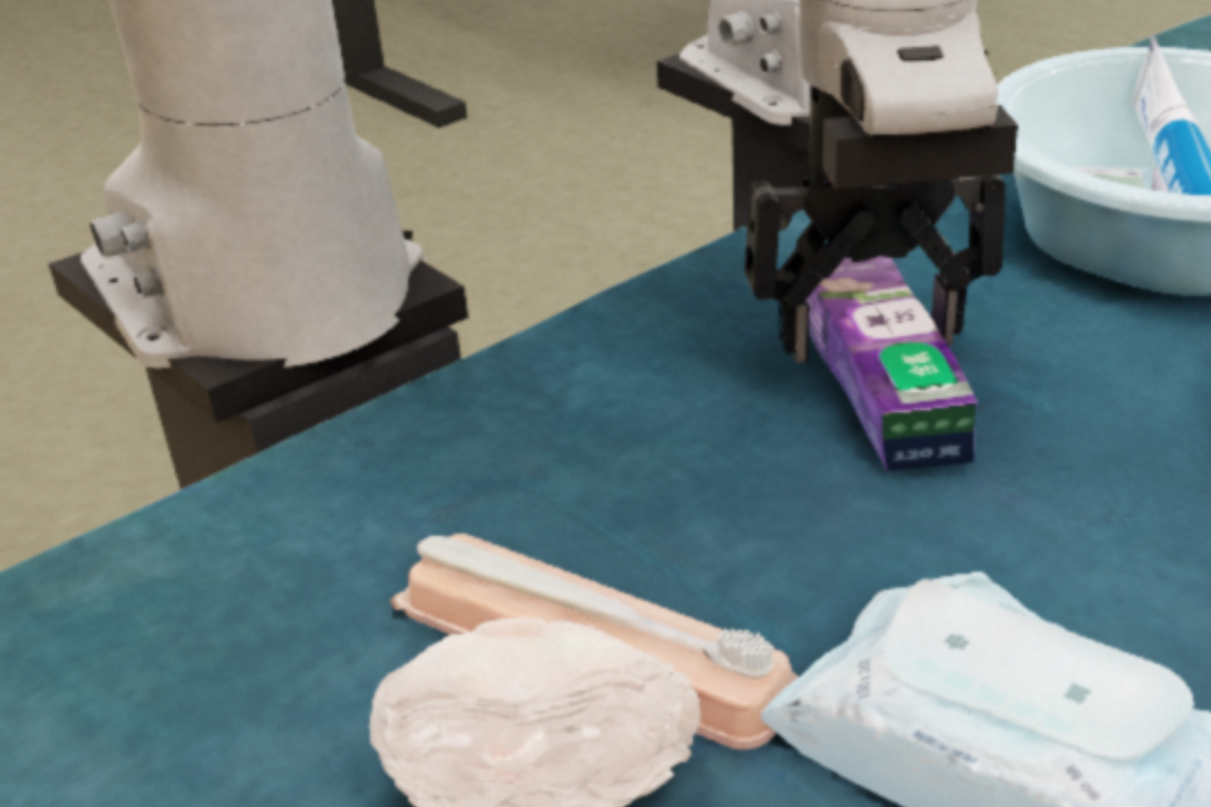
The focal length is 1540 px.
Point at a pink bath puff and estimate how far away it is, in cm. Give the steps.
Pixel: (577, 754)
Edge pixels: (370, 726), (699, 726)
Apparent size = 699 − 370 = 329 px
True size ≈ 12.7 cm
Depth = focal length × true size ÷ apparent size = 1540 × 12.7 ÷ 329 = 59.4 cm
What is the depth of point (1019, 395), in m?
0.893
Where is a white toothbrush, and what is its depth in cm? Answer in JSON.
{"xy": [754, 657], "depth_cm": 66.2}
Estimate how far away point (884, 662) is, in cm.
63.6
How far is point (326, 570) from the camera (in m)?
0.757
